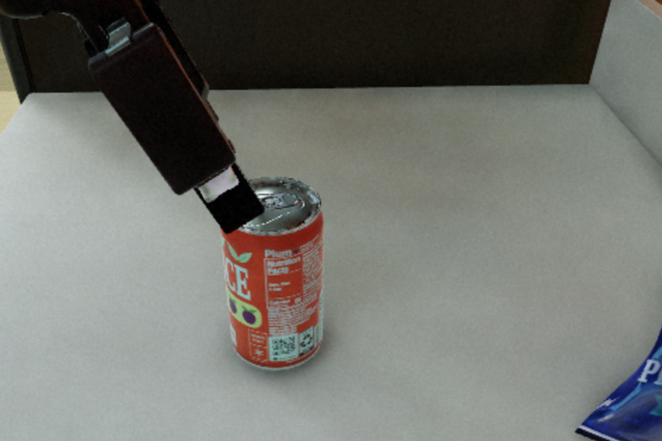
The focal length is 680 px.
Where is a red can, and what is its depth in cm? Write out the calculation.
Position in the image: (269, 301)
Edge pixels: (272, 176), (272, 369)
Span in pixels = 369 - 176 = 193 px
Physical span ≈ 11.2 cm
Distance = focal length × physical span / span in pixels = 680 × 11.2 / 193 = 39.5 cm
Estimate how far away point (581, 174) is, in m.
0.582
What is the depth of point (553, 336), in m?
0.428
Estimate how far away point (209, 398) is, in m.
0.390
